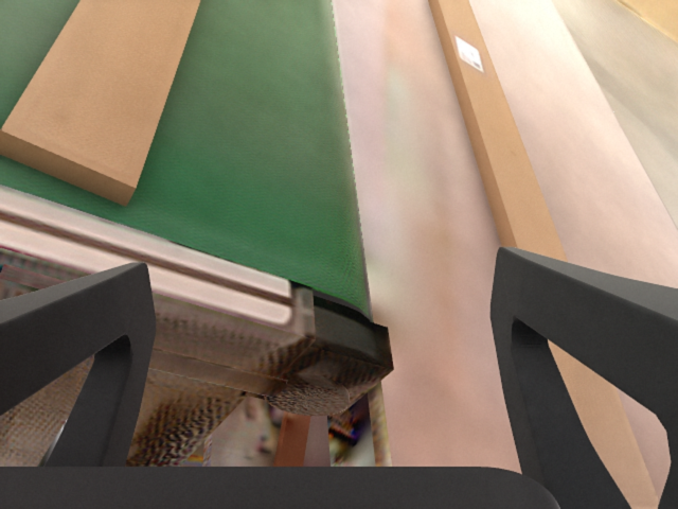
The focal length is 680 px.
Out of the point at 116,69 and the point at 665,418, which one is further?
the point at 116,69

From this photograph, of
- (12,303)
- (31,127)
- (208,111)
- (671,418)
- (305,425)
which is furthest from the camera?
(305,425)

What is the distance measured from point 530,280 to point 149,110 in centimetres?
41.8

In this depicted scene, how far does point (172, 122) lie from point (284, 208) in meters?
0.105

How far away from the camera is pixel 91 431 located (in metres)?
0.103

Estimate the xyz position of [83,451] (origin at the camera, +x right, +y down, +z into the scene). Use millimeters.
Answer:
(-38, 29, 101)

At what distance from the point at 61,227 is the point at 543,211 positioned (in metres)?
0.543

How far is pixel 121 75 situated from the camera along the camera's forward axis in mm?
478

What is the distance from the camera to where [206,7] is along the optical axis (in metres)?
0.634

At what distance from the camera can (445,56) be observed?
934 mm

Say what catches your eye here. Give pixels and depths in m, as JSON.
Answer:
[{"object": "long brown beam", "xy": [497, 158], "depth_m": 0.783}]

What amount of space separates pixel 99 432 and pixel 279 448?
0.833 m

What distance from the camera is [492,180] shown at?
0.752 metres

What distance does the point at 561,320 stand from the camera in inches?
3.44

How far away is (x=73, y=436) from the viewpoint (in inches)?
4.02

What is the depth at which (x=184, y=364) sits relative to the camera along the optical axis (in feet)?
1.420

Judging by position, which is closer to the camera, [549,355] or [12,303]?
[12,303]

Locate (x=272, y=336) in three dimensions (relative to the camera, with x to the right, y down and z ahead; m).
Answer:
(-0.042, 0.052, 0.431)
